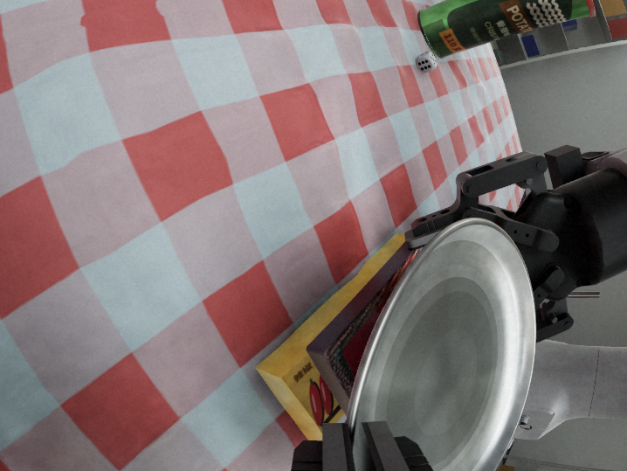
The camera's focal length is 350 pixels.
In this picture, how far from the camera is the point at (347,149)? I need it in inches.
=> 8.8 in
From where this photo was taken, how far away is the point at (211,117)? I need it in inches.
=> 6.3 in
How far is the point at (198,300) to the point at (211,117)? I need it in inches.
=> 3.5 in
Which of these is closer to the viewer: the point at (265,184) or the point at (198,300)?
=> The point at (198,300)
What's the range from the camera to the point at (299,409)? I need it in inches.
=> 6.5 in
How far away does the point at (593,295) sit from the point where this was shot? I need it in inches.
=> 32.7 in
